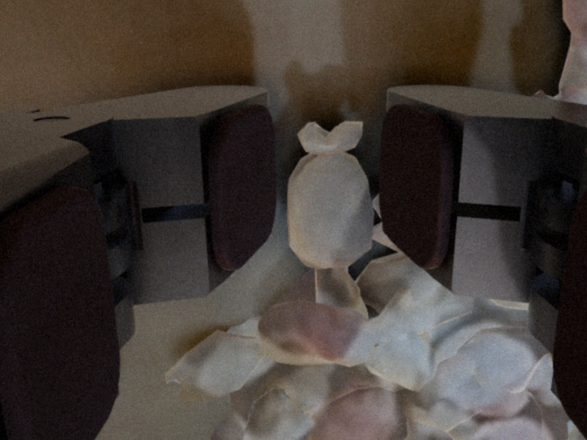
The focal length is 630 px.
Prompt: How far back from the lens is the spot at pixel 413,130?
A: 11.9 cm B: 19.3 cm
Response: A: 11.9 cm

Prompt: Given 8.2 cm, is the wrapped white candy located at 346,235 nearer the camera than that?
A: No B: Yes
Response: A: No

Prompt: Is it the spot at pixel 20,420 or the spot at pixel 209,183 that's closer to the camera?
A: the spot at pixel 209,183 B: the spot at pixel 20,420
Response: B: the spot at pixel 20,420

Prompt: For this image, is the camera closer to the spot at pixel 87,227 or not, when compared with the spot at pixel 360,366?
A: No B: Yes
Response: B: Yes

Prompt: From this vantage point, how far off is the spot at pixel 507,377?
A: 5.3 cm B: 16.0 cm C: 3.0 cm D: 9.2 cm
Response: B: 16.0 cm

